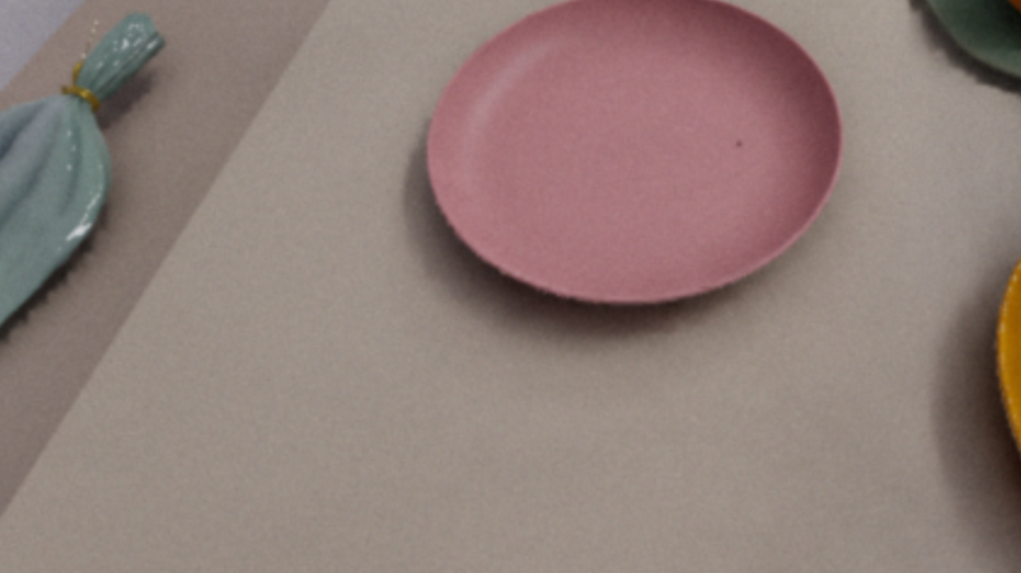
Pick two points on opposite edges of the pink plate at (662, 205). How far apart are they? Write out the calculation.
Real span ≈ 19.1 cm
Edges: (427, 145), (843, 145)
Span in pixels = 843 - 427 = 416 px
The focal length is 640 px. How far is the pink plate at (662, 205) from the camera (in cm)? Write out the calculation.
Depth = focal length · real span / span in pixels = 640 · 19.1 / 416 = 29.4 cm
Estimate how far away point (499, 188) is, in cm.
30.6
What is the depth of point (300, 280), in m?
0.295
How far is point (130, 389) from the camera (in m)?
0.274
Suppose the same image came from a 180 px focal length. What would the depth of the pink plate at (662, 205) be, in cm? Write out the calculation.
Depth = focal length · real span / span in pixels = 180 · 19.1 / 416 = 8.3 cm
